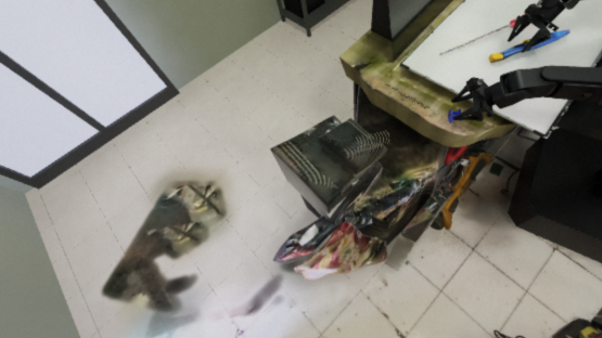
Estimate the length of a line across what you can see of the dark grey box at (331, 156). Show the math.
Real span ≈ 40.7 cm
Edge pixels: (313, 126), (360, 203)
Span in pixels = √((360 − 313)² + (203 − 126)²) = 90 px
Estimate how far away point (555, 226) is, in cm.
135.1
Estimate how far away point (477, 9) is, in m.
1.075
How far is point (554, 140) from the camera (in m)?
1.528
